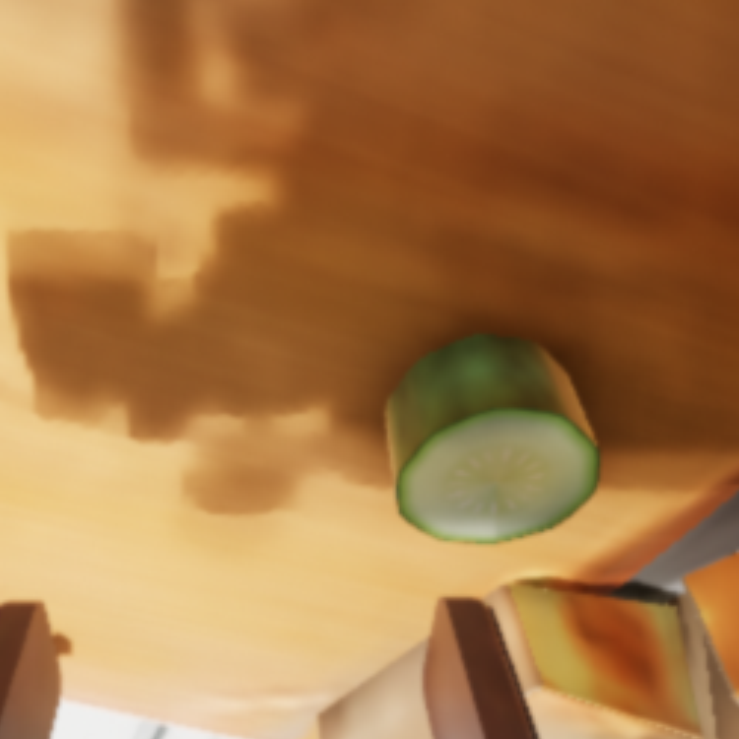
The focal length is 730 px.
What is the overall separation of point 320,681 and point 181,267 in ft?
0.48

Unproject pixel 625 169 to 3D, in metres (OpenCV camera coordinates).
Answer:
(0.037, -0.029, 0.124)

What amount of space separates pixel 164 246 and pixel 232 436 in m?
0.04

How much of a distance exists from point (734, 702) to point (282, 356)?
0.444 feet

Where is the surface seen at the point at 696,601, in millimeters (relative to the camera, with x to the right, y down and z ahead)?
(79, 59, 193)

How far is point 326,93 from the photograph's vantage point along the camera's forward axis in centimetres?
11.1

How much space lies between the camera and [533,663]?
6.63 inches

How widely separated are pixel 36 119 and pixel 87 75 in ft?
0.04

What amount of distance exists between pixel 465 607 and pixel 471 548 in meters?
0.08

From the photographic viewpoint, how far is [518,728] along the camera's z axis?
8.6cm

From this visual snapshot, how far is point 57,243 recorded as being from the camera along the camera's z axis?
12.0 centimetres

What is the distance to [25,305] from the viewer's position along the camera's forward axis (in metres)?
0.13

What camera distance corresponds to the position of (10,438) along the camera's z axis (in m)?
0.14

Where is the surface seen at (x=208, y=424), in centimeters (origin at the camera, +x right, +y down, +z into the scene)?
(-3.4, 1.2, 14.8)

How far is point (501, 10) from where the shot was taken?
10.8cm

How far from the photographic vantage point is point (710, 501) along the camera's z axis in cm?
17.8

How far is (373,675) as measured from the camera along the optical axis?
0.21 m
